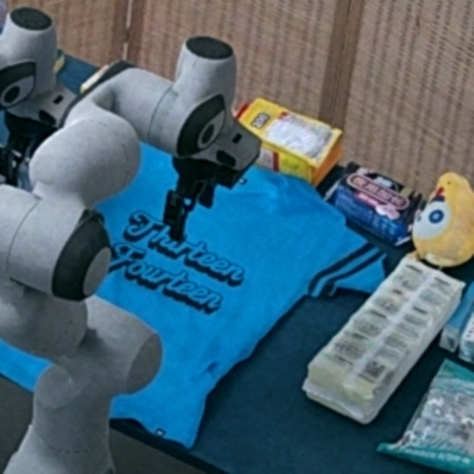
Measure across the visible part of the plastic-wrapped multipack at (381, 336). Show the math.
Real size ≈ 11.9 cm
Endpoints: (353, 315), (415, 361)
Size in pixels = √((415 − 353)² + (361 − 315)²) = 77 px
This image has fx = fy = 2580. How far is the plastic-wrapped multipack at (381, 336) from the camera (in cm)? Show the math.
Distance from the camera = focal length × real size ÷ size in pixels = 2580 × 11.9 ÷ 77 = 398.7 cm
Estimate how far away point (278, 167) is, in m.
4.33
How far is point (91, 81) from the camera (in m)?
4.51
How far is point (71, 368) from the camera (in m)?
3.56
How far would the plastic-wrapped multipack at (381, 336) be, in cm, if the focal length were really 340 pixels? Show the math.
Distance from the camera = focal length × real size ÷ size in pixels = 340 × 11.9 ÷ 77 = 52.5 cm
